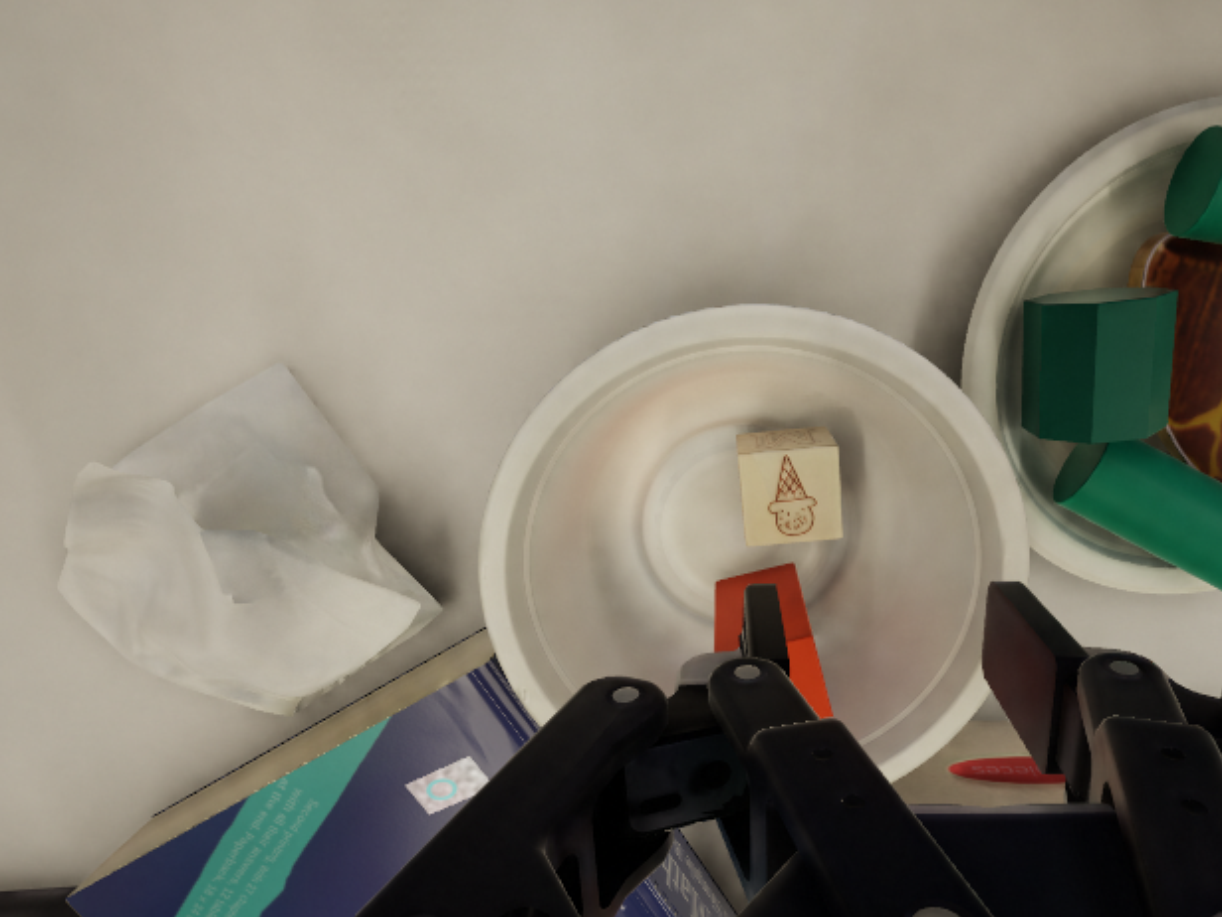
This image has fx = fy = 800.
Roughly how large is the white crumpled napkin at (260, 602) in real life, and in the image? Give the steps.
Real size ≈ 10.8 cm
Edges: (151, 438), (321, 694)
Size in the image = sqrt((321 - 151)^2 + (694 - 438)^2) = 307 px
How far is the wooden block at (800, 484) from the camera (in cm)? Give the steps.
Real size ≈ 3.0 cm
Edges: (740, 490), (840, 481)
Size in the image = sqrt((840 - 740)^2 + (490 - 481)^2) = 100 px
Depth = focal length * real size / size in the image = 800 * 3.0 / 100 = 24.0 cm
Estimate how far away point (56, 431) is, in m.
0.276
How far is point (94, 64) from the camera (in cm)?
24.2
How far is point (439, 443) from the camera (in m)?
0.276
